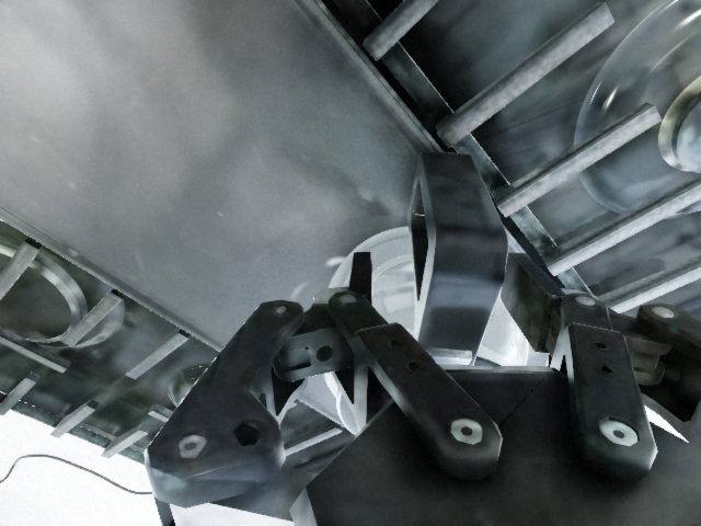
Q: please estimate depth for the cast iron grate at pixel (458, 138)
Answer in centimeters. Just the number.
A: 21
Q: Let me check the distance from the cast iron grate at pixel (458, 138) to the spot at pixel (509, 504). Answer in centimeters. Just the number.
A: 18
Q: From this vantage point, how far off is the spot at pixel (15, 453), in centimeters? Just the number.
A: 52
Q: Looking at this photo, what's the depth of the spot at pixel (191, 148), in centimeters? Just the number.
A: 22
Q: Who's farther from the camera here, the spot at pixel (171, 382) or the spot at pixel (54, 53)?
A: spot at pixel (171, 382)
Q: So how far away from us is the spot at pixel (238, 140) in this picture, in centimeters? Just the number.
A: 22
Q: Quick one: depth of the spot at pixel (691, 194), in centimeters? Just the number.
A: 22
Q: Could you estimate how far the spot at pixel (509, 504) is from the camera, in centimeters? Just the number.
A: 6
